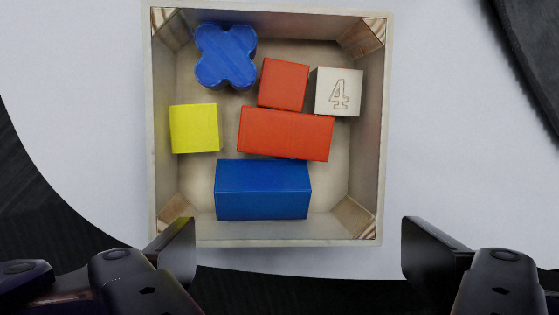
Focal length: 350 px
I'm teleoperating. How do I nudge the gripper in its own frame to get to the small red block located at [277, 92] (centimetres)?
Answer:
left 0.8 centimetres, up 6.2 centimetres and forward 8.5 centimetres
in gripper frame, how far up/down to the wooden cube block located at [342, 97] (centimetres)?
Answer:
up 5.9 centimetres
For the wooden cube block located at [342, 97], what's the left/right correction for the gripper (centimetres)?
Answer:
right 3.2 centimetres
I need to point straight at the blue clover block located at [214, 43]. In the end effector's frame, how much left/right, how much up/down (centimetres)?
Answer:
left 4.4 centimetres and up 8.9 centimetres
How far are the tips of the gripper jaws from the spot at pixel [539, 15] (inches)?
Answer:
9.6 inches
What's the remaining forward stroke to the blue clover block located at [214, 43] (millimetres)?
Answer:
72 millimetres
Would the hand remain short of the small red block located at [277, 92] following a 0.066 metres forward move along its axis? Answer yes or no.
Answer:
yes
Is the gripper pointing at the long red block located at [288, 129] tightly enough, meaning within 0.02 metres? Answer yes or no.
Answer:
no
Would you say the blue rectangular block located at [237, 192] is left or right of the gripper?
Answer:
left
